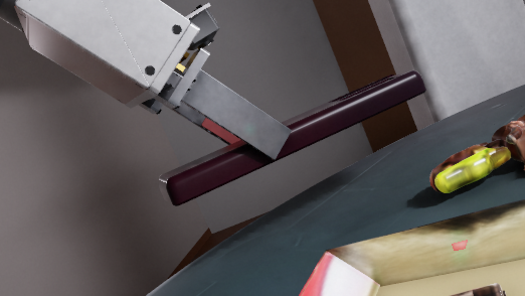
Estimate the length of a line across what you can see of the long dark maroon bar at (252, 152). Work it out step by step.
Physical size ≈ 19.8 cm
Endpoints: (161, 193), (422, 79)
Size in pixels = √((422 − 161)² + (193 − 79)²) = 285 px
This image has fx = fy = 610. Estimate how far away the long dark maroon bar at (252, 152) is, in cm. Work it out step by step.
Distance from the camera = focal length × physical size ÷ size in pixels = 610 × 19.8 ÷ 285 = 42.4 cm
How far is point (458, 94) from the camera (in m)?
0.686
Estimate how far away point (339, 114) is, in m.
0.418
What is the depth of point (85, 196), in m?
2.227
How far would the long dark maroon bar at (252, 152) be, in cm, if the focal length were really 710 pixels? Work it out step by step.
Distance from the camera = focal length × physical size ÷ size in pixels = 710 × 19.8 ÷ 285 = 49.3 cm
